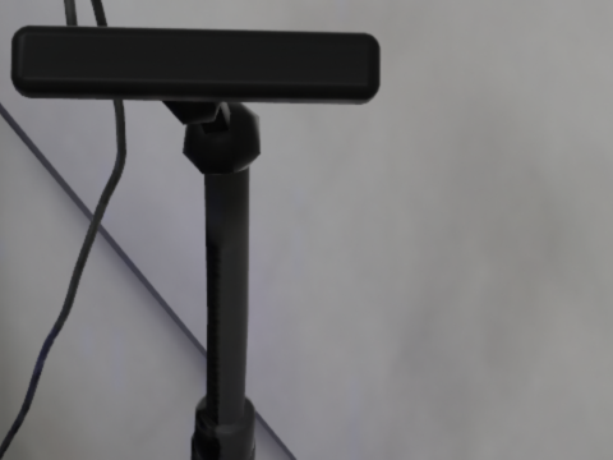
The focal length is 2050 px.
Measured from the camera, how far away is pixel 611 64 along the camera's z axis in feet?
3.226

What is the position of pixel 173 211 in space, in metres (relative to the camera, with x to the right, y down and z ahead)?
(-0.096, -0.013, 1.482)

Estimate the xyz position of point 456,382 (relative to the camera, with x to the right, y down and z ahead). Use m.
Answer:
(0.090, 0.091, 1.231)

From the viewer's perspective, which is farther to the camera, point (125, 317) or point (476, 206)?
point (125, 317)

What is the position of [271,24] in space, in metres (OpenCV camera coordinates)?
(-0.021, -0.125, 1.250)

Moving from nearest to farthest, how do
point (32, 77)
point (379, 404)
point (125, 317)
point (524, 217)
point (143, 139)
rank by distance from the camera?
point (32, 77) → point (524, 217) → point (379, 404) → point (143, 139) → point (125, 317)

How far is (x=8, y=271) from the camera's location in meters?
1.848

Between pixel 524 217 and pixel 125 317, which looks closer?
pixel 524 217

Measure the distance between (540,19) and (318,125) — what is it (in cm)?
26.0

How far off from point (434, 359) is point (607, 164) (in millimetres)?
260

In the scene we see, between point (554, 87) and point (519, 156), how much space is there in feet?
0.203

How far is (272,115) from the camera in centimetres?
129.5

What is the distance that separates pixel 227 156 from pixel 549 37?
17.2 centimetres

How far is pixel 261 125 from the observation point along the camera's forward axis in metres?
1.313

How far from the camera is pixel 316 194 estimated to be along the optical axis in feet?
4.224

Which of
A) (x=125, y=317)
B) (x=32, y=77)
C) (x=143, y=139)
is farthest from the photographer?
(x=125, y=317)

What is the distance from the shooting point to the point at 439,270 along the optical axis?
47.05 inches

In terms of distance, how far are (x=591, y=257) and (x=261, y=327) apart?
16.43 inches

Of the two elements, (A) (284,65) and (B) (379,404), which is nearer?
(A) (284,65)

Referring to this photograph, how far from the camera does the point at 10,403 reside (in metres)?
1.994

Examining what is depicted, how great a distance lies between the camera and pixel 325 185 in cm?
127.3

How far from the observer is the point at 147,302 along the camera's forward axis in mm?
1598

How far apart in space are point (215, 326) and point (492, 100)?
209 mm
